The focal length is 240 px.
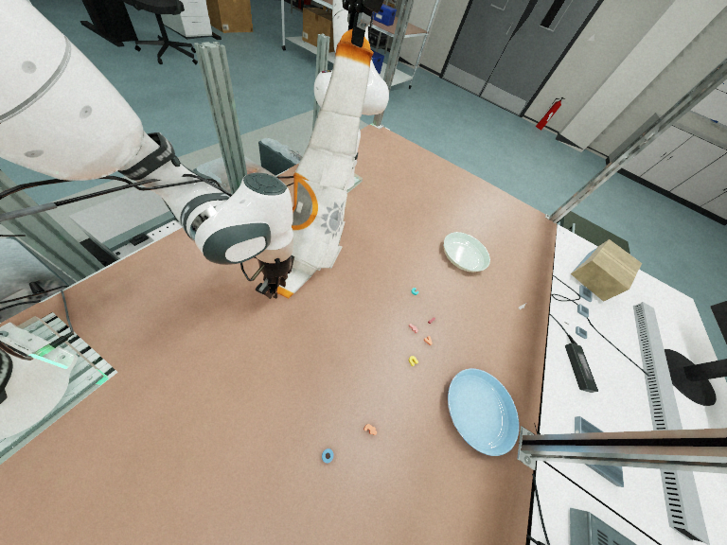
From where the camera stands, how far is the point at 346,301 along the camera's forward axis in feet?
2.490

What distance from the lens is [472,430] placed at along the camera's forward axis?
62.7cm

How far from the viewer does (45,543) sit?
38.9 centimetres

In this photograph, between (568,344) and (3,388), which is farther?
(568,344)

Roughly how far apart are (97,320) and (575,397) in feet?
4.381

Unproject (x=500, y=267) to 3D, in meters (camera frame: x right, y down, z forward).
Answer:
(0.570, -0.022, 1.014)

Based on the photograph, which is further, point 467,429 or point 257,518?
point 467,429

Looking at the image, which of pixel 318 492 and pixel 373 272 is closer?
pixel 318 492

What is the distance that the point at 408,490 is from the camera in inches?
20.89

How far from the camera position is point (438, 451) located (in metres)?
0.585

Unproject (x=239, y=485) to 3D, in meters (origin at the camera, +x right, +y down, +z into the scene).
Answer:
(-0.243, 0.417, 0.475)

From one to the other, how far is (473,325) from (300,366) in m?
0.568

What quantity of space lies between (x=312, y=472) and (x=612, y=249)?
4.869 ft

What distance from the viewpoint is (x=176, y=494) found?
0.450 m

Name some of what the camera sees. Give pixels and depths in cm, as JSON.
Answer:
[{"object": "green plate", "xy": [466, 254], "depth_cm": 100.5}, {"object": "blue plate", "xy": [481, 401], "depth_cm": 67.2}, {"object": "carton", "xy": [598, 272], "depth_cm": 100.7}, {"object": "black box", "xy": [579, 360], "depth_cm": 81.2}]

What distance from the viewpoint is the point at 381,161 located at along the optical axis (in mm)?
1273

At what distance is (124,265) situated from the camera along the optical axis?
0.665m

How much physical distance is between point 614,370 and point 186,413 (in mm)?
1309
